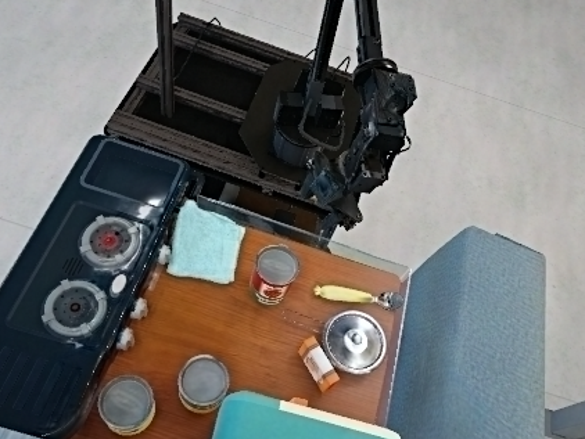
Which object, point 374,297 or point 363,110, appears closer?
point 363,110

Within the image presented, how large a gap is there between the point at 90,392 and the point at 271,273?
0.289m

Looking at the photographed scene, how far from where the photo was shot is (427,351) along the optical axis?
33.68 inches

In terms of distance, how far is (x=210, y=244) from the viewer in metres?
0.843

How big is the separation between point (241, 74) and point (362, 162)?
0.644 meters

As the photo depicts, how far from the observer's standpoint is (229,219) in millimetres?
878

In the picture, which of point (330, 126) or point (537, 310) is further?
point (330, 126)

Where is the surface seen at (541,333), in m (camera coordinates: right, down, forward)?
(0.359, 0.164, 0.749)

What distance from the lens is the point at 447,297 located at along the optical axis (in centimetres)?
86.5

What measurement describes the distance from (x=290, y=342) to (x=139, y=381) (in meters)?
0.231

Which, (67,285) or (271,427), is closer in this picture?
(271,427)

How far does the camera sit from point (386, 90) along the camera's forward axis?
54.8cm

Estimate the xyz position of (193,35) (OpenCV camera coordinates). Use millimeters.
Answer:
(-216, -400, 1156)

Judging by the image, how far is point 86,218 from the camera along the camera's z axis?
2.608 ft

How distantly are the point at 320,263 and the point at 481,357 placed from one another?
28.7cm

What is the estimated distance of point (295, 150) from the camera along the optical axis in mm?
895

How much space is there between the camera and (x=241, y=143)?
102.8 cm
